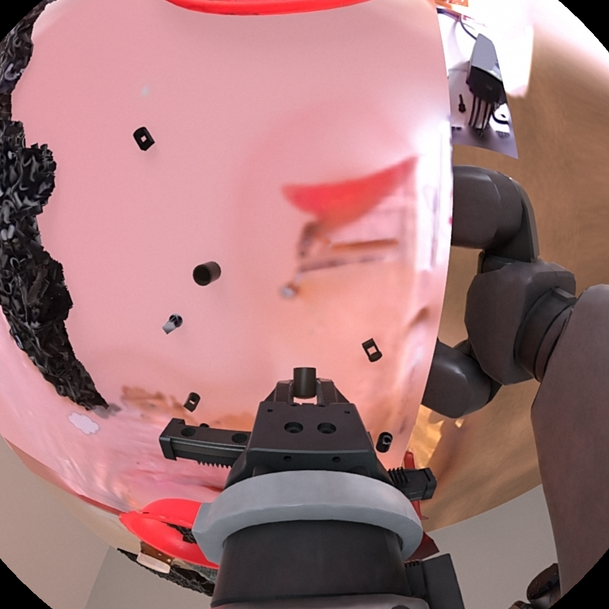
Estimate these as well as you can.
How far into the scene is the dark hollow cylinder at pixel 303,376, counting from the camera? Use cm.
It's 16.3 centimetres away.
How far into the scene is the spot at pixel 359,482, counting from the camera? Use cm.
It's 5.7 centimetres away.
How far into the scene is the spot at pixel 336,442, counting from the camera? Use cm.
It's 7.1 centimetres away.
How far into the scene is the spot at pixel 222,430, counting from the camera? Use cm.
It's 9.1 centimetres away.
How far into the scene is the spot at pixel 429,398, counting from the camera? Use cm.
It's 33.1 centimetres away.
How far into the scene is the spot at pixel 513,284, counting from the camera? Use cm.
It's 20.3 centimetres away.
